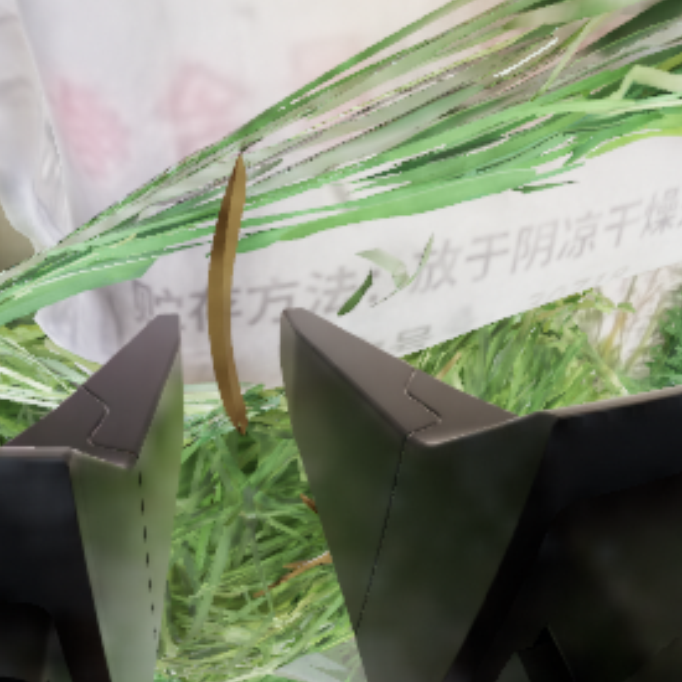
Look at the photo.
Input: The spot at pixel [660, 142] closer than 330 mm to the lens? Write 1 for yes and 0 for no.
Output: 1
Input: Estimate depth: the spot at pixel [398, 192].
Output: About 146 mm.
Input: Kindly provide the distance between the spot at pixel [345, 465] and the spot at pixel [660, 142].
Output: About 142 mm.
Input: At what distance from the camera does the spot at pixel [345, 465] appear?
Output: About 83 mm.
Input: what is distance of the spot at pixel [584, 680] to the camera
Output: About 42 mm.
Input: How do the spot at pixel [321, 541] and the spot at pixel [293, 189] compare, which is closer to the camera?
Output: The spot at pixel [293, 189].
Input: How far apart, point to point, are the spot at pixel [132, 174] and the spot at pixel [398, 192]?
Output: About 63 mm.
Input: What is the distance between the camera and the spot at pixel [132, 174]?
Output: About 132 mm.
